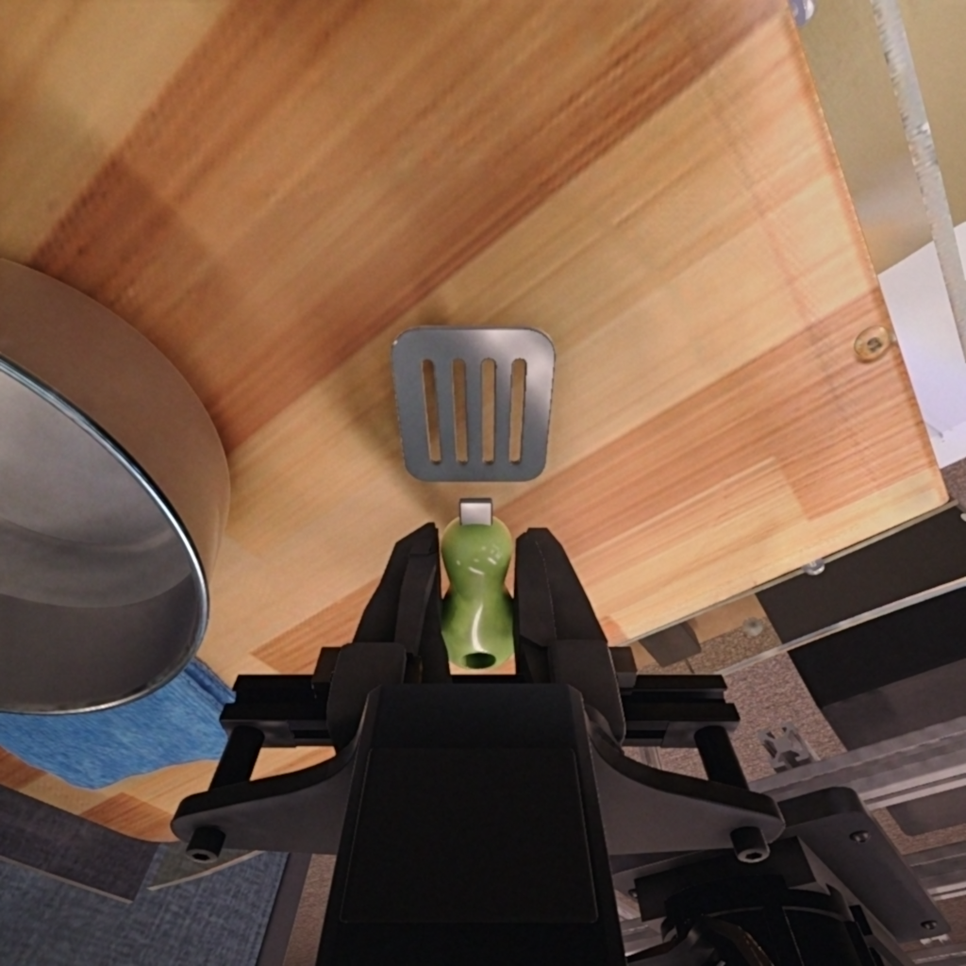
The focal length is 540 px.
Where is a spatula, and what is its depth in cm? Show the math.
Position in the image: (536, 433)
Edge pixels: (396, 403), (551, 403)
Size in pixels = 551 − 396 = 155 px
True size ≈ 3.3 cm
Depth = focal length × true size / size in pixels = 540 × 3.3 / 155 = 11.5 cm
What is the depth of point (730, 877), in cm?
24.9
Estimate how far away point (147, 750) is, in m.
0.225
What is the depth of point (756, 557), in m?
0.169
